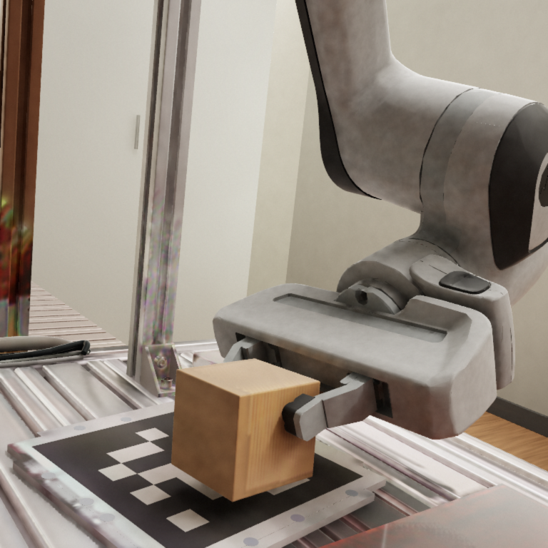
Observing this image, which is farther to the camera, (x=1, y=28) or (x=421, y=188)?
(x=1, y=28)

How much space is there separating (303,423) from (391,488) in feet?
0.370

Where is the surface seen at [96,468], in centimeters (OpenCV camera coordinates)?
(-10.7, 11.7, 40.2)

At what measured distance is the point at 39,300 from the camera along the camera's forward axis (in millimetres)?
1250

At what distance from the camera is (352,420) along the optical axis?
0.367 meters

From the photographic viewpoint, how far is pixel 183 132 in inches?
21.59

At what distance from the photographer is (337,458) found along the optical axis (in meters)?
0.454

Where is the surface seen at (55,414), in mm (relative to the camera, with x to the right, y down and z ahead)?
(-161, 104, 492)

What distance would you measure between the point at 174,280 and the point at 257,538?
0.889ft

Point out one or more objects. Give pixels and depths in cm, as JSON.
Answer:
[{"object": "small block", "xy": [224, 408], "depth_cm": 34.9}]

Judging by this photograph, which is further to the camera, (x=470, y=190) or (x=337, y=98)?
(x=337, y=98)

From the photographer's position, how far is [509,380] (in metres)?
0.408

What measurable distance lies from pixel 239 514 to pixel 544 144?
290mm

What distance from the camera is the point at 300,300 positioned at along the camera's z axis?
18.76 inches

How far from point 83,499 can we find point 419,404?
0.621 feet

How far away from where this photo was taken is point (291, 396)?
0.365m

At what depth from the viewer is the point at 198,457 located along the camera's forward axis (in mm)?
368

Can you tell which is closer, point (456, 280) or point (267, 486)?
point (267, 486)
